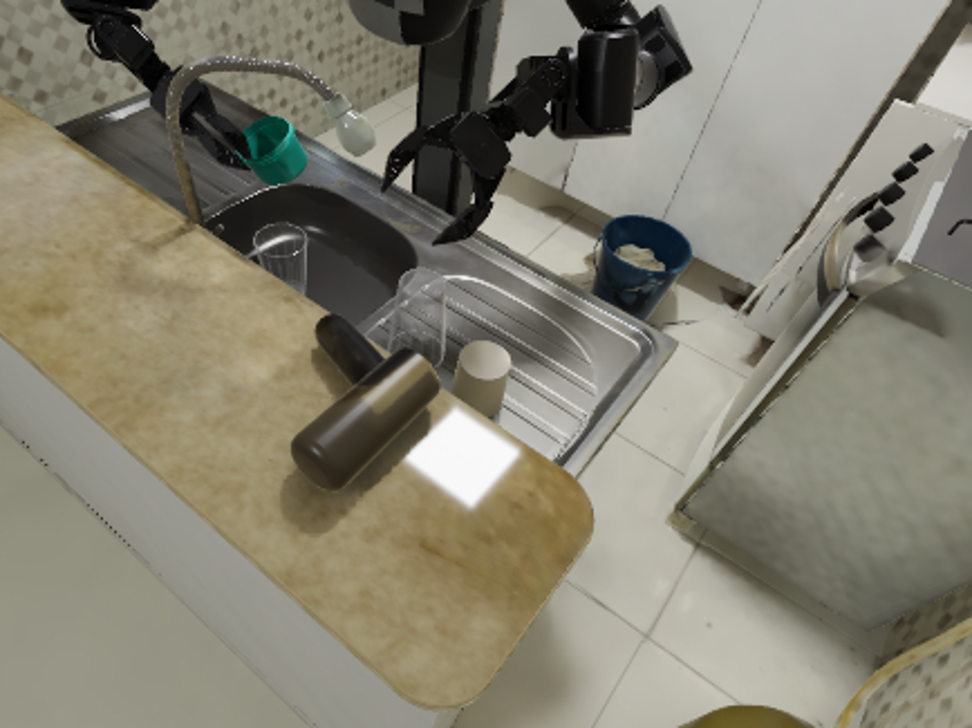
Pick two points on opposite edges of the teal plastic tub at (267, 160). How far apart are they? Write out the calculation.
Actual size ≈ 9.3 cm
Edge pixels: (253, 171), (293, 131)
Size in pixels = sqrt((293 - 253)^2 + (171 - 131)^2) = 57 px
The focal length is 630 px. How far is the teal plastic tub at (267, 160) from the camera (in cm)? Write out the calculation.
Distance = focal length * actual size / size in pixels = 630 * 9.3 / 57 = 102.8 cm
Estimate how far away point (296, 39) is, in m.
2.452
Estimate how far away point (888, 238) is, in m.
1.104
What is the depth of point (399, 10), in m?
1.136
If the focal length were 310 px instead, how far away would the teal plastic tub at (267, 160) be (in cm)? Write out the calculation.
Distance = focal length * actual size / size in pixels = 310 * 9.3 / 57 = 50.6 cm
